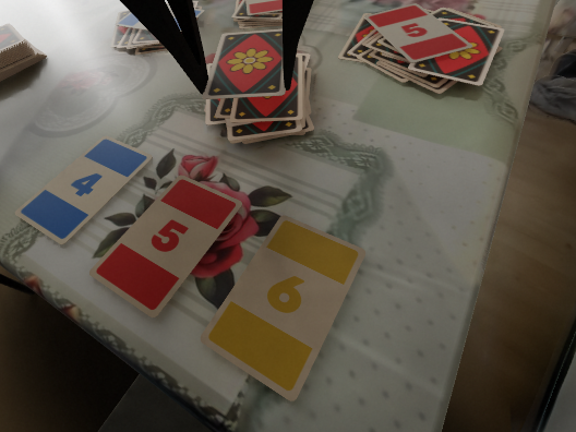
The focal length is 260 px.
(1) Tell me if the card at (322, 268) is wider than 3 in. (Y/N)
Solution: N
(2) Which is nearer to us in this shot, the grey cloth at (562, 99) or the card at (322, 268)?
Solution: the card
(3) Please, the length of the card at (322, 268)?
Solution: 3.3 in
